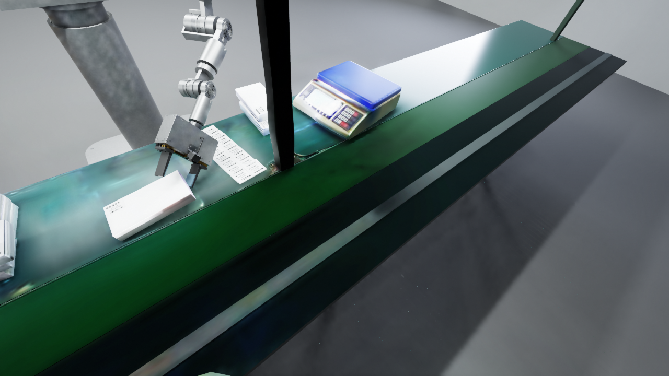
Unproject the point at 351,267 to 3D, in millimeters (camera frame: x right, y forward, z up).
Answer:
(44, 683, -205)

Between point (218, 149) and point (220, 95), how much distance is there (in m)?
1.697

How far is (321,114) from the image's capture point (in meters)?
1.007

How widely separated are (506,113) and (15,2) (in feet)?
5.480

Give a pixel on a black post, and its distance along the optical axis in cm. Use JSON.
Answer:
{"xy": [279, 87], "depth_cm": 63.4}

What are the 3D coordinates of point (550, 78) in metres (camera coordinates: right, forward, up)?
(1.222, 1.499, 0.621)

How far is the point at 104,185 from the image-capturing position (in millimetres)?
766

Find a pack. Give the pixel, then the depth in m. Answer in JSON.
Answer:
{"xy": [132, 212], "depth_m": 0.676}

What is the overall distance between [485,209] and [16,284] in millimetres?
2116

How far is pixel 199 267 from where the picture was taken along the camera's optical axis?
2.120ft

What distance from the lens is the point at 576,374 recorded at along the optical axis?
1230 millimetres

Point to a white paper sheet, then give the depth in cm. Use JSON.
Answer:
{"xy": [234, 154], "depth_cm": 88.7}

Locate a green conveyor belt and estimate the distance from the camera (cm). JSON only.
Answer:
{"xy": [210, 231], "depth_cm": 70.8}

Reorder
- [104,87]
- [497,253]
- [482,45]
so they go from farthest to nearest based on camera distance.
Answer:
[482,45] → [497,253] → [104,87]

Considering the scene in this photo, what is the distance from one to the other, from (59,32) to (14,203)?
0.483m

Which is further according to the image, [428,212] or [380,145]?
[380,145]

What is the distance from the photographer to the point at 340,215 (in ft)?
2.561

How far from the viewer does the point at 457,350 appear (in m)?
1.244

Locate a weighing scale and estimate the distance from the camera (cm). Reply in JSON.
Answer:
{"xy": [354, 115], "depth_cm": 97.9}

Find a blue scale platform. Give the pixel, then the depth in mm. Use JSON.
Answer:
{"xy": [349, 72], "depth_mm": 1111}

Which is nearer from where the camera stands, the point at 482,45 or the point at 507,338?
the point at 507,338

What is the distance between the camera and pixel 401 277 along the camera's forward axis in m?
1.443

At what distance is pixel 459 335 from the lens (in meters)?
1.286
